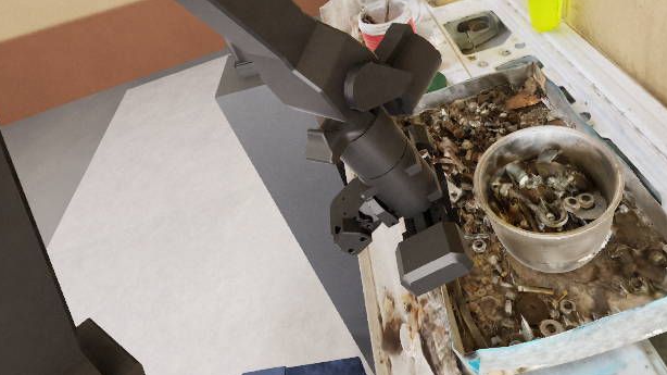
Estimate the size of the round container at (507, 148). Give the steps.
Physical size: about 13.4 cm
Opposite edges: (474, 169), (612, 220)
Apparent size = sqrt((612 - 474)^2 + (220 - 169)^2) = 147 px
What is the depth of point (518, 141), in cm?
50.6
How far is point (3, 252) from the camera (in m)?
0.19
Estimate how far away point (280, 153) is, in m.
0.83
